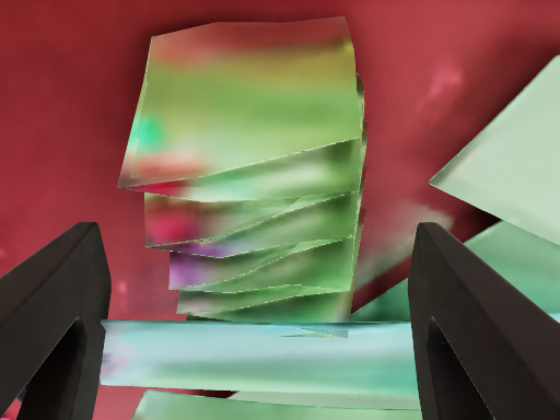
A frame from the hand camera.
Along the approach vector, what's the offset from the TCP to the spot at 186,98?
0.7 centimeters
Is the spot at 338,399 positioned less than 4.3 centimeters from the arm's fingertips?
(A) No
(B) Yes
(A) No
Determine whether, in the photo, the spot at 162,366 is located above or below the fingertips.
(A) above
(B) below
(B) below
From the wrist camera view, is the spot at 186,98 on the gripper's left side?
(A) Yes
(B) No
(A) Yes
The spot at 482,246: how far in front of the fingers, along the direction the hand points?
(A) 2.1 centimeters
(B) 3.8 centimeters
(A) 2.1 centimeters
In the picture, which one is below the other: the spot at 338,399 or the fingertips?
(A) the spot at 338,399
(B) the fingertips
(A) the spot at 338,399
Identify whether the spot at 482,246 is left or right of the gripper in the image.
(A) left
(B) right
(B) right
